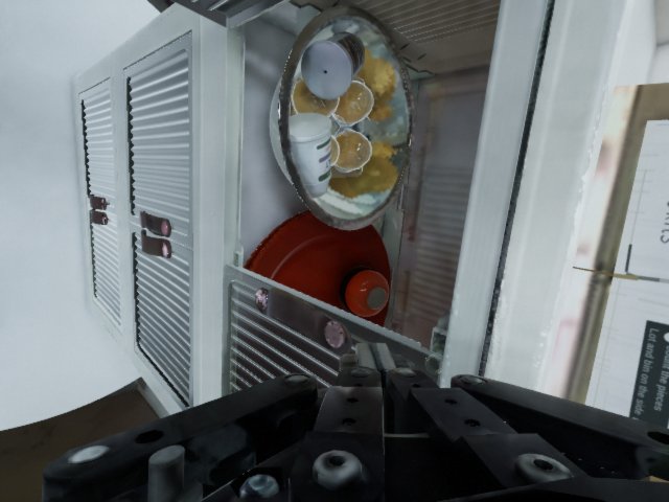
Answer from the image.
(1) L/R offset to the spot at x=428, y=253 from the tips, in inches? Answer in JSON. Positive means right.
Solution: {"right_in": 4.6}
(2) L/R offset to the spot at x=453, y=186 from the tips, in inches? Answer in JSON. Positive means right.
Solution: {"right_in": 5.6}
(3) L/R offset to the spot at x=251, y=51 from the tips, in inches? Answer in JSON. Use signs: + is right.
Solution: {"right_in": -3.6}
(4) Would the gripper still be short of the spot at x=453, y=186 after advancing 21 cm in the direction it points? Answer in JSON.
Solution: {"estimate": true}
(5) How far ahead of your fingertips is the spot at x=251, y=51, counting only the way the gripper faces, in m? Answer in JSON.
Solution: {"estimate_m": 0.163}
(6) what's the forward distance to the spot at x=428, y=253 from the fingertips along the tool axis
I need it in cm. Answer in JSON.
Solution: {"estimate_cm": 33.2}
